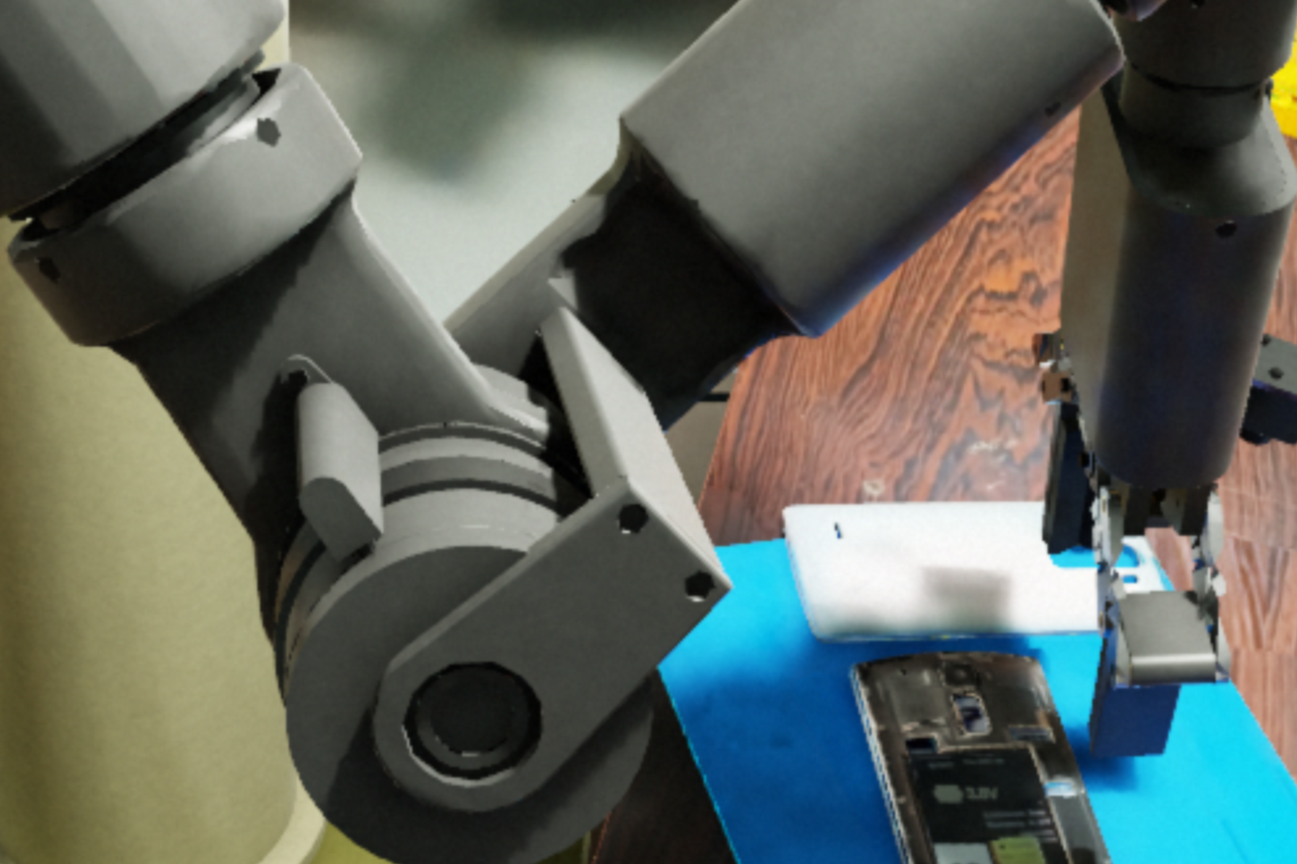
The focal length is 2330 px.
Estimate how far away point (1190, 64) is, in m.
0.580
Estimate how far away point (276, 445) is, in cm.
45.2
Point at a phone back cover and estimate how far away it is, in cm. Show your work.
Pixel: (983, 565)
Endpoints: (793, 574), (1054, 567)
Span in pixels = sqrt((1054 - 793)^2 + (574 - 567)^2) = 261 px
Real span: about 9.9 cm
Distance from the camera = focal length * real span / span in pixels = 2330 * 9.9 / 261 = 88.4 cm
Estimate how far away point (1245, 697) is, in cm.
84.5
